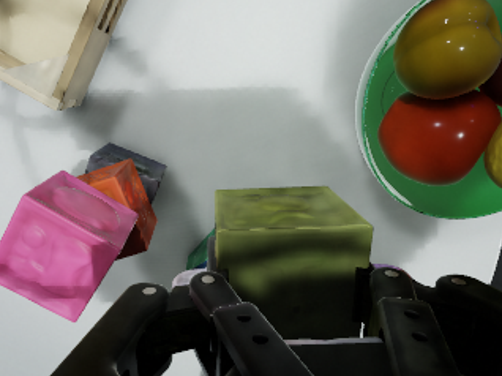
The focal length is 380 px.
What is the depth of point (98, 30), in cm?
26.8
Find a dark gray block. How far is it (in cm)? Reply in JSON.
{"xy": [155, 174], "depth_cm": 30.6}
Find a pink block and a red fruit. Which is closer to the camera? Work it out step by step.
Pink block: at (84, 233), depth ≈ 19.1 cm
Red fruit: at (434, 128), depth ≈ 25.5 cm
Compare the depths: 19.1 < 25.5
Closer to the camera: pink block
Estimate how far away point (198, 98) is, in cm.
32.0
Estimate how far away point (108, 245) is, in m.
0.193
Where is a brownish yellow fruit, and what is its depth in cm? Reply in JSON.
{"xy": [457, 37], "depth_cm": 21.4}
